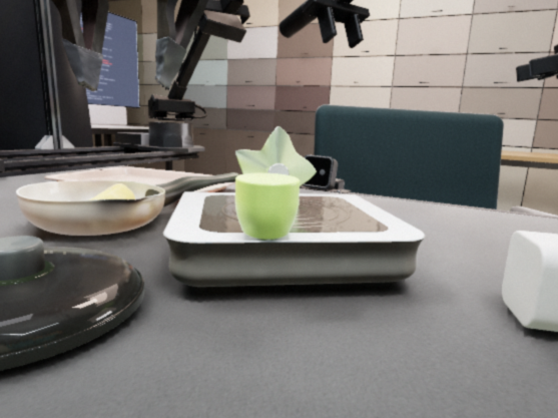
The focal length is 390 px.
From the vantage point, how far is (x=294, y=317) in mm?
195

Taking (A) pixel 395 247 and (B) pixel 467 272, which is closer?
(A) pixel 395 247

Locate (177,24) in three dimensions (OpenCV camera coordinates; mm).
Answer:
(-70, -128, 275)

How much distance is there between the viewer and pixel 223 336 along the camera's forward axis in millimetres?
176

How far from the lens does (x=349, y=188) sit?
0.967 metres

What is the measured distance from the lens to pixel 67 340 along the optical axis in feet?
0.503

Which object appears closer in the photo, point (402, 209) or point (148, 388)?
point (148, 388)

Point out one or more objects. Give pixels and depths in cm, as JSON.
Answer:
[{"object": "white rounded block", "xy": [541, 266], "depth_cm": 17.5}, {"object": "white pan", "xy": [92, 216], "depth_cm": 28.7}, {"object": "white toy cooker", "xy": [214, 245], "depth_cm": 19.7}, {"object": "black pot lid", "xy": [28, 281], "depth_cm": 17.8}]

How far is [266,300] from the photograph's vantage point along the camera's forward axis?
0.213 m

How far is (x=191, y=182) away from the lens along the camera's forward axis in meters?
0.389

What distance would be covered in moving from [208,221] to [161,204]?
0.392 feet

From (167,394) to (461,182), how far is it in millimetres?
1024

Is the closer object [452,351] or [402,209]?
[452,351]

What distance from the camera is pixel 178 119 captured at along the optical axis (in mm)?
916

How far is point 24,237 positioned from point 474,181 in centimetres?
104.5

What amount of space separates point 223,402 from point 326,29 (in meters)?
0.487

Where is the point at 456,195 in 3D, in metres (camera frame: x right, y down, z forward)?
(0.465, -0.034, 1.013)

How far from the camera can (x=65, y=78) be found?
2.809ft
